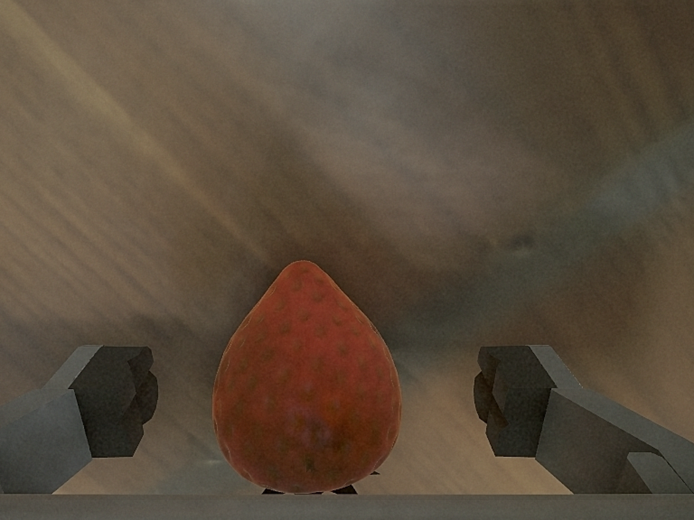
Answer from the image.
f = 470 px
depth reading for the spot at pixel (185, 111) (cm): 10.5
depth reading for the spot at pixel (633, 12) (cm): 10.0
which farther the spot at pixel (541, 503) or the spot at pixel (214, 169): spot at pixel (214, 169)
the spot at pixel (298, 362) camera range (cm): 9.0
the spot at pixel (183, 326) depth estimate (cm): 12.6
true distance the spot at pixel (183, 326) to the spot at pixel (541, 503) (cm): 9.7
